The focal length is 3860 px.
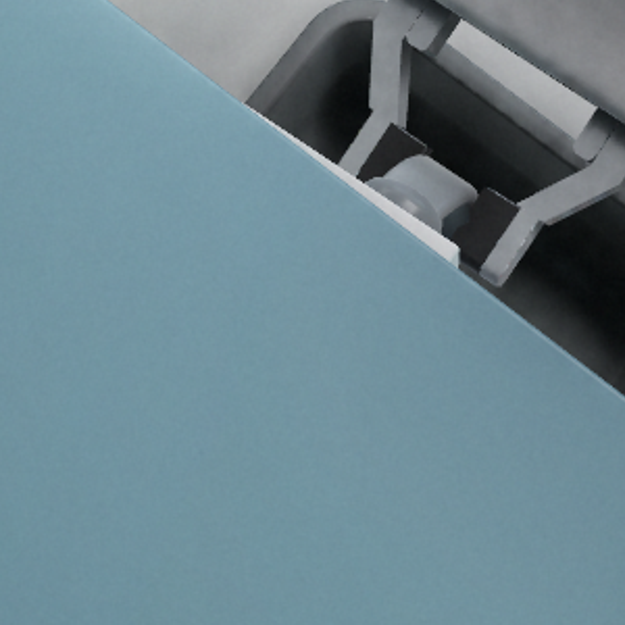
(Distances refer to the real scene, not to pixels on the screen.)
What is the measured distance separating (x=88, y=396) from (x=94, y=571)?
37 mm

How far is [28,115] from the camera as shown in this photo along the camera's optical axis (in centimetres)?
81.5

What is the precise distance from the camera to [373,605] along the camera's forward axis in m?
0.796

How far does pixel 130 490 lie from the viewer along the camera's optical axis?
2.629 ft

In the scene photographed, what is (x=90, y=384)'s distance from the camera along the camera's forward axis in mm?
805

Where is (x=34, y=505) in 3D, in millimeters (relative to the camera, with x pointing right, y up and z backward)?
(-58, -40, -801)

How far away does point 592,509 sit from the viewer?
0.798m

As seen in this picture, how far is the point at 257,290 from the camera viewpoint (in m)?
0.808

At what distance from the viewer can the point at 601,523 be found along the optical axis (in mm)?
797

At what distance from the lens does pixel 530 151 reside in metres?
1.223

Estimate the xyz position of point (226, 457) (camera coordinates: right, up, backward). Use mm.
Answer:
(-18, -30, -802)

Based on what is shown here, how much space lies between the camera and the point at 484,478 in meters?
0.800

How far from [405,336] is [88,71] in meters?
0.088

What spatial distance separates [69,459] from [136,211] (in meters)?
0.054

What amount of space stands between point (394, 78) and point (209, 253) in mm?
89

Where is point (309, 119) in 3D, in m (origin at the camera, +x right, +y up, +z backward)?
(-0.001, 0.063, -1.259)
